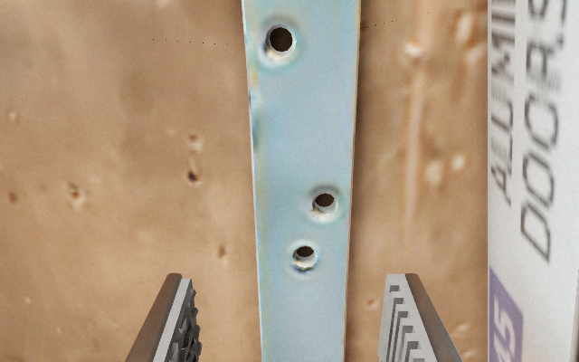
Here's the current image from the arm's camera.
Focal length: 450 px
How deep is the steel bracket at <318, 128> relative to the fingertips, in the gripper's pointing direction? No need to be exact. 2 centimeters in the pointing direction.
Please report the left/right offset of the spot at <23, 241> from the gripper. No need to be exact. For the spot at <23, 241>: 8 centimeters left.
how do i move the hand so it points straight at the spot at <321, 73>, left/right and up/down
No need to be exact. Adjust 1 centimeter right and 5 centimeters up.
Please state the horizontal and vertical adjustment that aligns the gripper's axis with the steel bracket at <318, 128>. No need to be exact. Just 1 centimeter right and 4 centimeters up.
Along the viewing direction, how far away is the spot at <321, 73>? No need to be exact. Depth: 10 centimeters.
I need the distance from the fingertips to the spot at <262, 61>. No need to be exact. Looks like 6 centimeters.
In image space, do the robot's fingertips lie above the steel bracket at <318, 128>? No.
